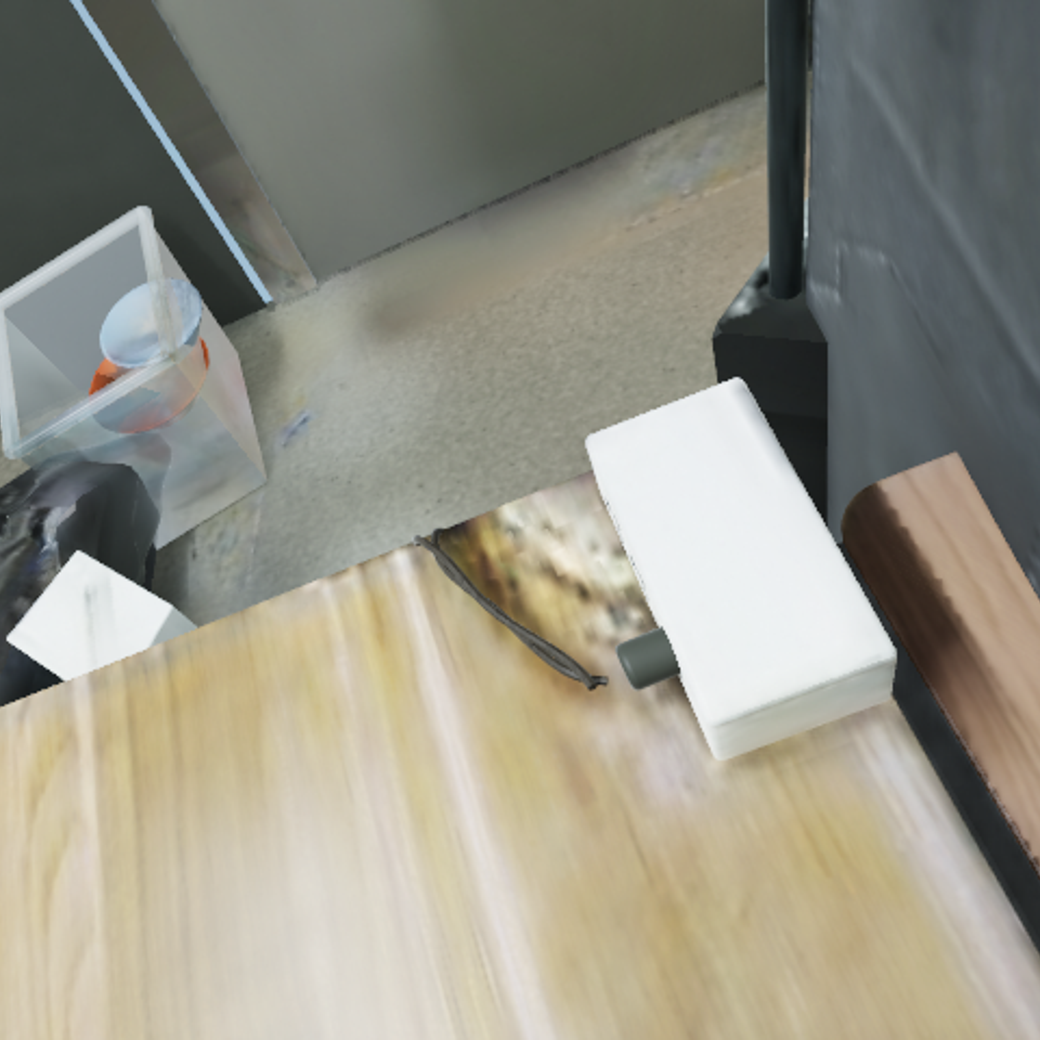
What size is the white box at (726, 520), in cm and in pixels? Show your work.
Physical size ~ 14.4 cm
Edges: (675, 401), (815, 727)
Size in pixels = sqrt((815 - 675)**2 + (727 - 401)**2) = 355 px
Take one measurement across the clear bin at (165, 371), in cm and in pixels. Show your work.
Physical size ~ 43.7 cm
Edges: (38, 269), (195, 526)
Size in pixels = sqrt((195 - 38)**2 + (526 - 269)**2) = 301 px
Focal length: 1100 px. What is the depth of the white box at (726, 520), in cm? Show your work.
Distance from the camera = focal length * physical size / size in pixels = 1100 * 14.4 / 355 = 44.6 cm
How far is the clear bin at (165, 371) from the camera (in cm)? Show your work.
Distance from the camera = focal length * physical size / size in pixels = 1100 * 43.7 / 301 = 159.7 cm
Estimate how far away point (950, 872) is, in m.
0.390
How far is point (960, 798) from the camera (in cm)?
45.5
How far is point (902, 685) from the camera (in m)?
0.484
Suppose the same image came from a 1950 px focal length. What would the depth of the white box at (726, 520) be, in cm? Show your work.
Distance from the camera = focal length * physical size / size in pixels = 1950 * 14.4 / 355 = 79.1 cm
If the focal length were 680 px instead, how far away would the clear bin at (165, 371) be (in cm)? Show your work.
Distance from the camera = focal length * physical size / size in pixels = 680 * 43.7 / 301 = 98.7 cm
